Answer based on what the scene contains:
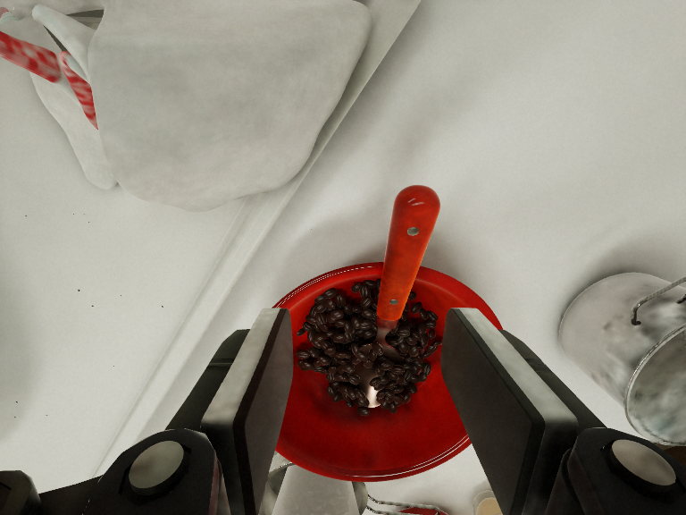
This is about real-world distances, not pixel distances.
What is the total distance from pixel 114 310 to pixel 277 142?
0.187 m

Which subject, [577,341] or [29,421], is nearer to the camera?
[577,341]

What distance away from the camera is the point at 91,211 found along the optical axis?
0.639 ft

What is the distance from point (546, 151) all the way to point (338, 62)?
151mm

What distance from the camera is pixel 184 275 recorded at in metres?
0.212

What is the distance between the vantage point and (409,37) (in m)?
0.173

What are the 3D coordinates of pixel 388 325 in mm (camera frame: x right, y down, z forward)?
(27, 40, 179)

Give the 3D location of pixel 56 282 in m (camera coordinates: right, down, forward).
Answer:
(-0.200, 0.018, 0.210)

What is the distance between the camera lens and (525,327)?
0.788 feet

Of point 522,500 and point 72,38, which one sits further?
point 72,38

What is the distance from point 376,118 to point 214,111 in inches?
4.31

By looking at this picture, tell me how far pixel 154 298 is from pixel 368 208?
166 mm

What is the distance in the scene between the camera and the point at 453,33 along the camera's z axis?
173 mm

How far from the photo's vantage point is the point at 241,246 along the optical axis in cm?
17.8

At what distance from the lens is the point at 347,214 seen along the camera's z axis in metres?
0.205

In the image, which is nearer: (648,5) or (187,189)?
(187,189)

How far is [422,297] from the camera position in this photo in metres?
0.214
